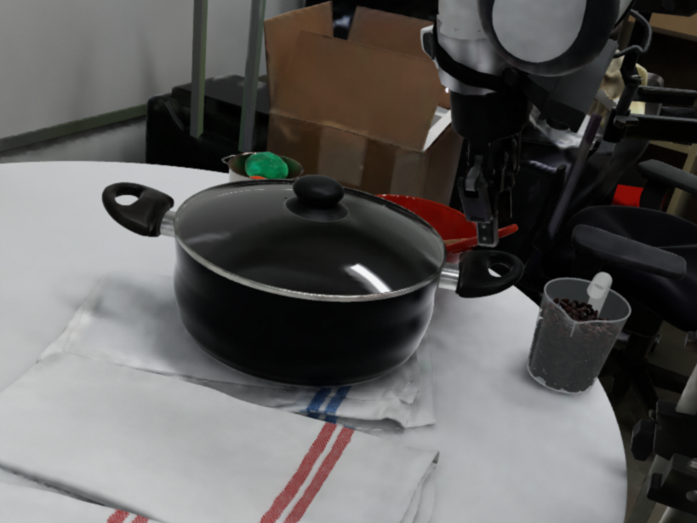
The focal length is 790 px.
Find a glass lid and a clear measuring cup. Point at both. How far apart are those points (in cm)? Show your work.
Glass lid: pixel (352, 232), depth ≈ 67.2 cm
Clear measuring cup: pixel (574, 370), depth ≈ 73.3 cm
Offset across the image ≈ 23.6 cm
Depth offset = 73.3 − 67.2 = 6.1 cm
Total distance = √(offset across the image² + depth offset²) = √(23.6² + 6.1²) = 24.4 cm
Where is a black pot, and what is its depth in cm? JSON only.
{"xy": [351, 351], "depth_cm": 65.1}
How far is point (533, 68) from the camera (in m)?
0.576
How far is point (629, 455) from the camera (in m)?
1.869
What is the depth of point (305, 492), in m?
0.580
